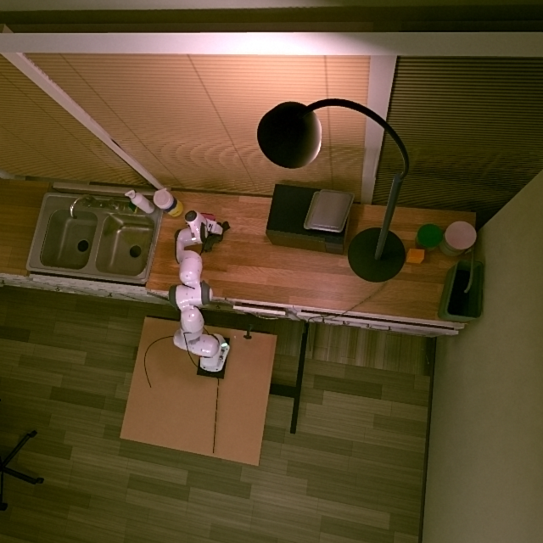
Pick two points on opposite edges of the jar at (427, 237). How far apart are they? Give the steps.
Actual size: about 12.5 cm
Edges: (417, 233), (440, 242)
Apparent size = sqrt((440 - 417)^2 + (242 - 233)^2) = 25 px
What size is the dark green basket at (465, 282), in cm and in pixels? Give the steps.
Actual size: about 32.3 cm
Edges: (458, 321), (463, 259)
Apparent size = sqrt((463 - 458)^2 + (321 - 259)^2) = 62 px
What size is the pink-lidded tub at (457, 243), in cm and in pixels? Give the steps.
Actual size: about 21.8 cm
Edges: (443, 252), (471, 224)
Apparent size = sqrt((471 - 443)^2 + (252 - 224)^2) = 40 px
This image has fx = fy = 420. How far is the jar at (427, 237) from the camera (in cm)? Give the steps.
Depth = focal length * actual size / apparent size = 420 * 12.5 / 25 = 210.0 cm
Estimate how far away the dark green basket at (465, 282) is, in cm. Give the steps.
Depth = focal length * actual size / apparent size = 420 * 32.3 / 62 = 218.8 cm
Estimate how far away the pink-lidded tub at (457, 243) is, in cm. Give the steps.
Depth = focal length * actual size / apparent size = 420 * 21.8 / 40 = 228.9 cm
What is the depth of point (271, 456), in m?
3.127
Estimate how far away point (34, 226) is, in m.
2.808
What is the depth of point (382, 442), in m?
3.019
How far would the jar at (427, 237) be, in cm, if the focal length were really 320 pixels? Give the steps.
Depth = focal length * actual size / apparent size = 320 * 12.5 / 25 = 160.0 cm
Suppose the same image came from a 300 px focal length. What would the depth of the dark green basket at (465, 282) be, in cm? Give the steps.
Depth = focal length * actual size / apparent size = 300 * 32.3 / 62 = 156.3 cm
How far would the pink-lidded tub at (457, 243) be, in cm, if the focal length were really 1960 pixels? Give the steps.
Depth = focal length * actual size / apparent size = 1960 * 21.8 / 40 = 1068.2 cm
